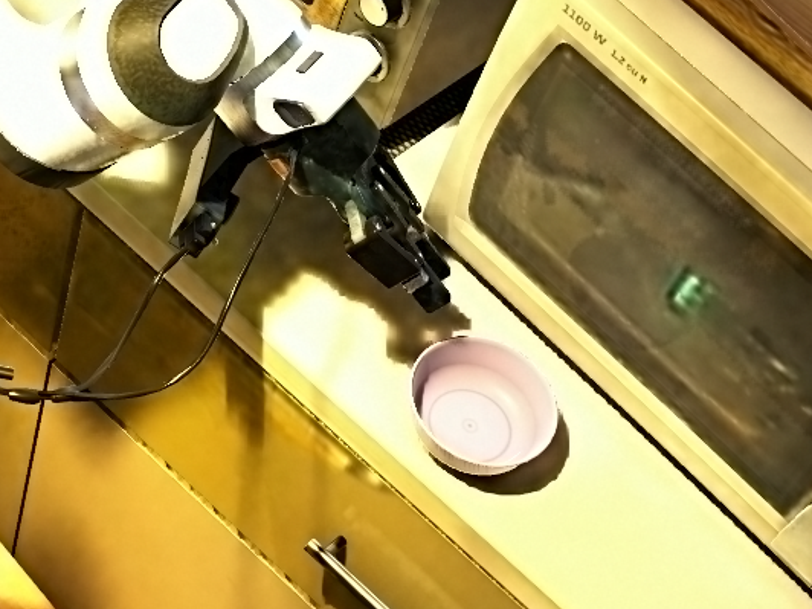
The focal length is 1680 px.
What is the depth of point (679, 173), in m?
1.150
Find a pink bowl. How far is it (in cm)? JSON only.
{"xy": [499, 420], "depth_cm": 128.8}
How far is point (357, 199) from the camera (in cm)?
115.3
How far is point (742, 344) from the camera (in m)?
1.186
